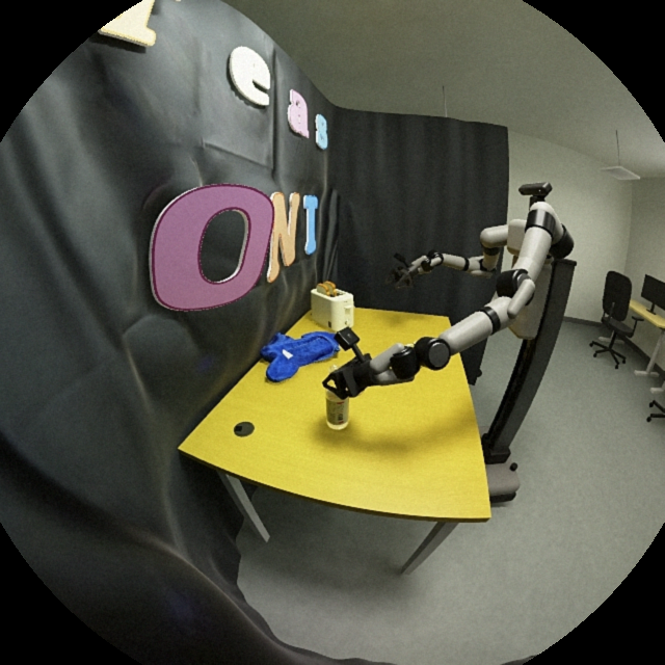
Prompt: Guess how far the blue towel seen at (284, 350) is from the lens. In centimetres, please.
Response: ~99.9 cm

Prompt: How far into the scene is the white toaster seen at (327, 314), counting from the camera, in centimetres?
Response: ~122.5 cm

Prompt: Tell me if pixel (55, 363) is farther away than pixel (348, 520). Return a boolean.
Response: False

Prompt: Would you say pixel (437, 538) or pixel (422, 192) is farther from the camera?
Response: Pixel (422, 192)

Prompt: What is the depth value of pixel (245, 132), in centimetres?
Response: ~57.6 cm

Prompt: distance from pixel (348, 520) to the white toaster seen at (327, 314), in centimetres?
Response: ~101.3 cm

